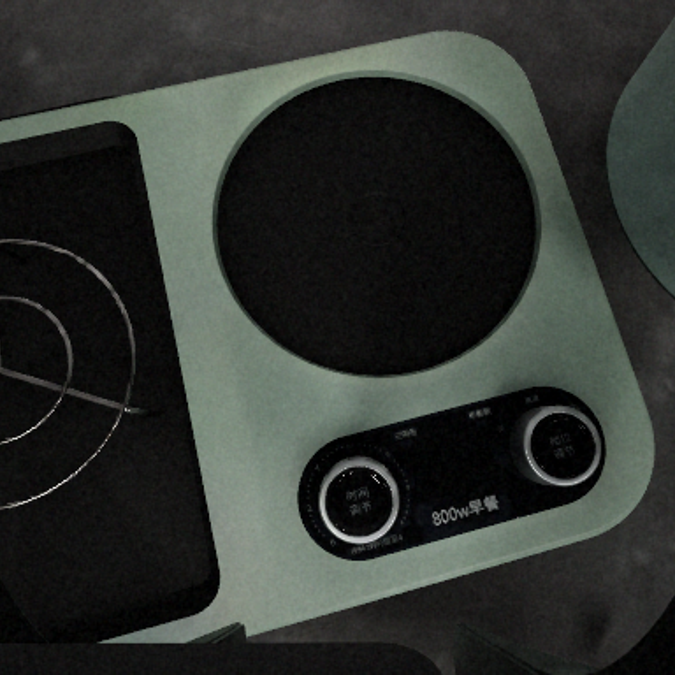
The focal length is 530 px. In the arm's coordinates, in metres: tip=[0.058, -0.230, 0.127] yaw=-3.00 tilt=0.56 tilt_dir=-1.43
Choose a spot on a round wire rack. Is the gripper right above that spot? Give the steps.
Round wire rack: pixel (132, 364)
Going straight down, the gripper lands at: (351, 570)
Gap right in the picture ≈ -0.088 m
Gap up in the picture ≈ 0.082 m
Picture right, in the arm's axes = (cos(yaw), sin(yaw)) = (cos(-3.00), sin(-3.00)) = (-0.990, -0.141)
Picture up, in the arm's axes = (-sin(yaw), cos(yaw)) = (0.141, -0.990)
Move = gap right × picture right + gap up × picture up = -0.088 × (-0.990, -0.141) + 0.082 × (0.141, -0.990) = (0.099, -0.069) m
Target = tip + move = (0.058, -0.230) + (0.099, -0.069) = (0.157, -0.299) m
Distance to move = √(0.099² + (-0.069)²) = 0.121 m
Lined up (within 0.02 m)? 0.121 ≥ 0.02, so no
